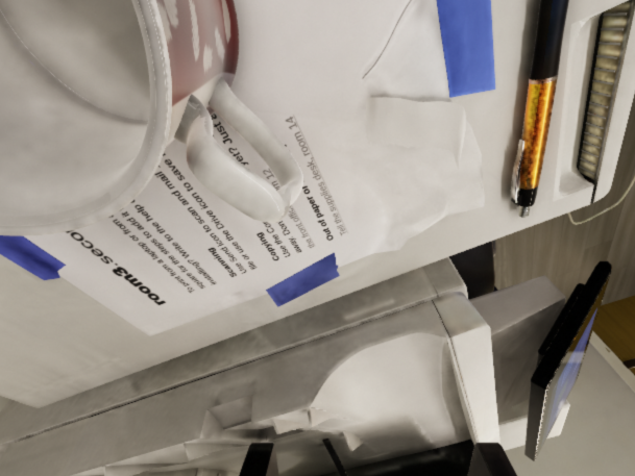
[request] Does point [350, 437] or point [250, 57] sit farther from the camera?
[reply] Point [350, 437].
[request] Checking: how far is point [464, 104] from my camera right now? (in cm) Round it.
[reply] Roughly 15 cm.
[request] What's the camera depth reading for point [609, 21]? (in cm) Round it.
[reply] Roughly 14 cm.
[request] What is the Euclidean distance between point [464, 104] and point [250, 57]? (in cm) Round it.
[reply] Roughly 11 cm.
